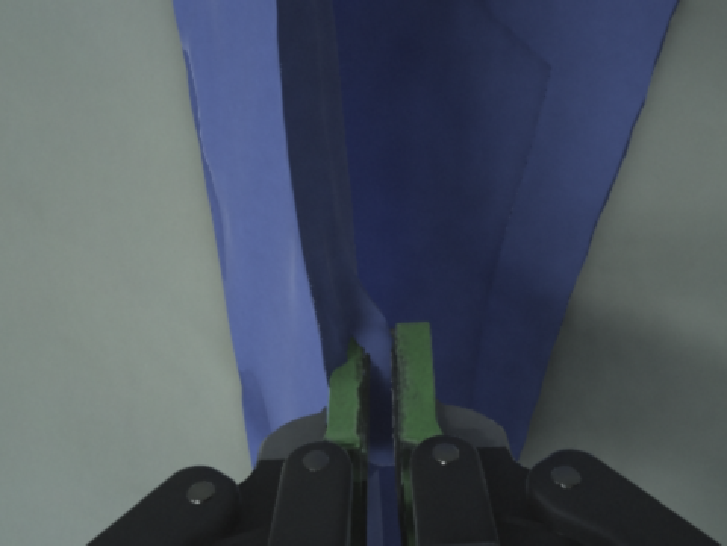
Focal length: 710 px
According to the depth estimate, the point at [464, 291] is 33.9 cm from the camera.
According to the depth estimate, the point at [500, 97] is 29.6 cm from the camera.
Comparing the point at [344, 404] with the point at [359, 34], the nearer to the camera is the point at [344, 404].
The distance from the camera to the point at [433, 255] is 33.5 cm.
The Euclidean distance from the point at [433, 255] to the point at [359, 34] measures 10.5 cm.
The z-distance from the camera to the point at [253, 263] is 34.9 cm.
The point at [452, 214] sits 32.4 cm from the camera.
